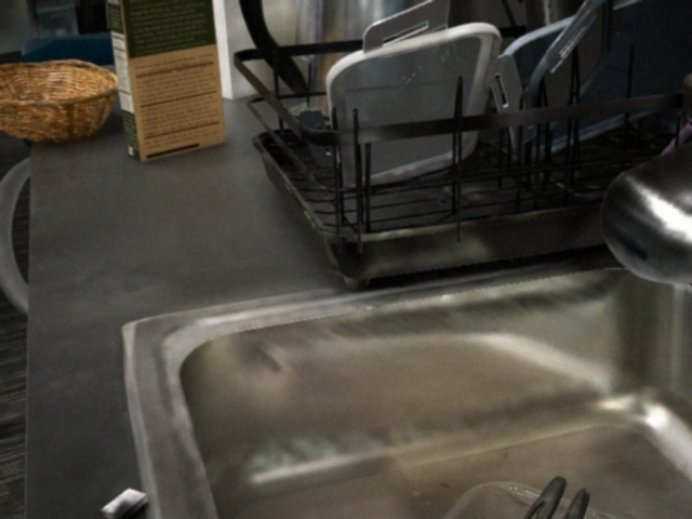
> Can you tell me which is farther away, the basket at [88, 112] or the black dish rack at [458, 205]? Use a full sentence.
Comparing the black dish rack at [458, 205] and the basket at [88, 112], the more distant object is the basket.
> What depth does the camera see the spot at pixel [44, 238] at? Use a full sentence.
The z-distance from the camera to the spot at pixel [44, 238] is 79.2 cm.
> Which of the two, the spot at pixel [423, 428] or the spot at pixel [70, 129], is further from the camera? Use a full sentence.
Of the spot at pixel [423, 428] and the spot at pixel [70, 129], the one with the larger depth is the spot at pixel [70, 129].
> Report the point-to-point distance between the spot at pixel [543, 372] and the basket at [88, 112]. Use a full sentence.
The real-world distance between the spot at pixel [543, 372] and the basket at [88, 112] is approximately 58.4 cm.
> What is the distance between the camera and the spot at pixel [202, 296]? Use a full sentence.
The spot at pixel [202, 296] is at a depth of 67.8 cm.
